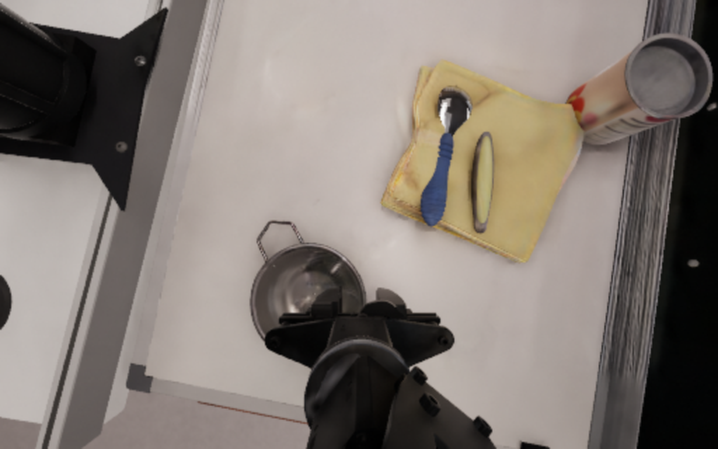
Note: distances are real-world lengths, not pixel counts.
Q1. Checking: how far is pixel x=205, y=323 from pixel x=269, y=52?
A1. As the crow flies, pixel x=205, y=323 to pixel x=269, y=52 is 0.277 m.

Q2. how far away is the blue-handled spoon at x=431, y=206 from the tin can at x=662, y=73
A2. In the real scene, the tin can at x=662, y=73 and the blue-handled spoon at x=431, y=206 are separated by 0.207 m, point to point.

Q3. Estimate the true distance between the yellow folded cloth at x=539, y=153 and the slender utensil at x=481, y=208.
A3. distance from the yellow folded cloth at x=539, y=153 to the slender utensil at x=481, y=208 is roughly 0.081 m

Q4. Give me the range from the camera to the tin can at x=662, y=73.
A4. From the viewpoint of this photo, the tin can at x=662, y=73 is 0.184 m away.

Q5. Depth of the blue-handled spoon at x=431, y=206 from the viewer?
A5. The blue-handled spoon at x=431, y=206 sits 0.201 m from the camera.

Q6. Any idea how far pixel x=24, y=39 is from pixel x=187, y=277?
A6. Taking depth into account, pixel x=24, y=39 and pixel x=187, y=277 are 0.198 m apart.

